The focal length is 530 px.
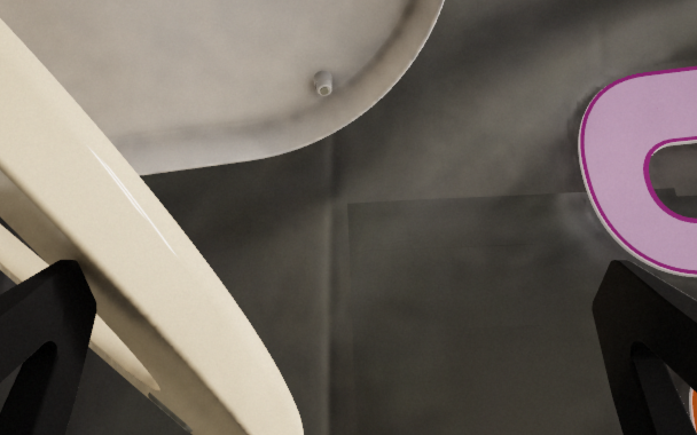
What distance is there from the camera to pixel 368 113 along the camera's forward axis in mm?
662

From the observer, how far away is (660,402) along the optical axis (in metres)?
0.090

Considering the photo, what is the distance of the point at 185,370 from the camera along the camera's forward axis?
11.2cm

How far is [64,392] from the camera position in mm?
96

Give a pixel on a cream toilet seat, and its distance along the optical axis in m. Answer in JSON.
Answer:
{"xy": [79, 172], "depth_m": 0.089}

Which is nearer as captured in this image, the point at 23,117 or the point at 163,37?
the point at 23,117

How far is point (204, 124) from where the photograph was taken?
1.454ft

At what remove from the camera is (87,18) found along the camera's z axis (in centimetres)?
35.7

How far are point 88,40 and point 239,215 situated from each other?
11.05 inches

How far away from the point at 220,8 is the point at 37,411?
33.3cm

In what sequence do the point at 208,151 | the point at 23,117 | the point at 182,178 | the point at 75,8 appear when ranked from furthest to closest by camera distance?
the point at 182,178, the point at 208,151, the point at 75,8, the point at 23,117

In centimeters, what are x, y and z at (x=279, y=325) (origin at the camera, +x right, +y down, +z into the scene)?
(-8.2, 12.7, 62.6)

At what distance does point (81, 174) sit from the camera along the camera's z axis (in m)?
0.089

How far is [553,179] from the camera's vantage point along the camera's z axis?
649mm

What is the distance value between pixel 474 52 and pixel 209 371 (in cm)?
65.8

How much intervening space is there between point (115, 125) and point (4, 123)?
37.6 centimetres

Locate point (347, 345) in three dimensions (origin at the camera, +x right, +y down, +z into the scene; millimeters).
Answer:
(-1, 145, 605)

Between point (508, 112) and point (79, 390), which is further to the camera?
point (508, 112)
